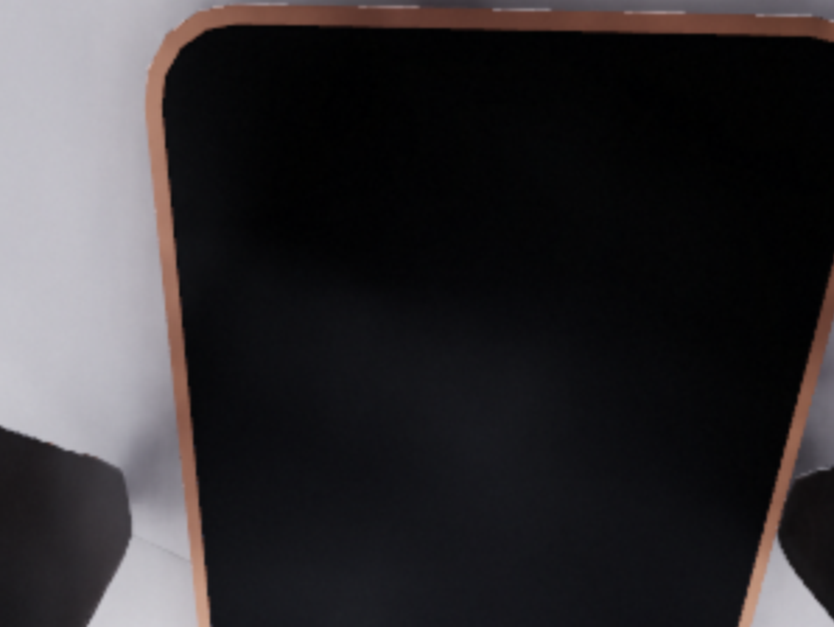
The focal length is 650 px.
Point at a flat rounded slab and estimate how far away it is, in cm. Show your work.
Location: (479, 314)
Opposite edges: (181, 475), (791, 475)
Size in pixels = 791 − 181 = 610 px
True size ≈ 7.5 cm
Distance from the camera = focal length × true size / size in pixels = 650 × 7.5 / 610 = 8.0 cm
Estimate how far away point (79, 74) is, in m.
0.074
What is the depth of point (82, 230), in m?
0.080
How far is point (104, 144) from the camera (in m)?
0.077
